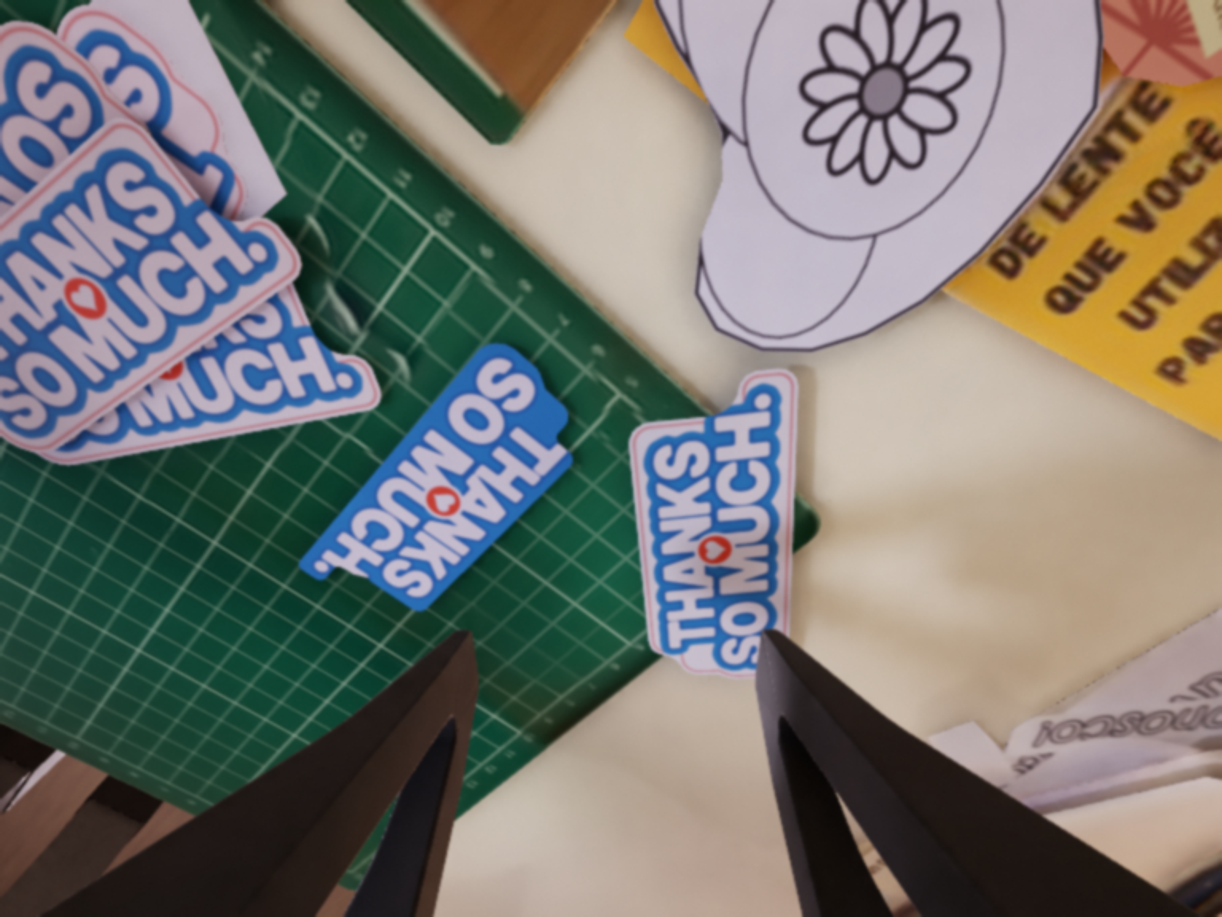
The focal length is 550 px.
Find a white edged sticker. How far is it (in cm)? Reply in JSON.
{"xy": [708, 502], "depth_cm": 13.2}
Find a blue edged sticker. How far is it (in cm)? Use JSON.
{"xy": [409, 519], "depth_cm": 13.7}
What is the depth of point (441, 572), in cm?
14.3
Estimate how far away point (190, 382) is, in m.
0.123
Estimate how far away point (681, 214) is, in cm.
11.0
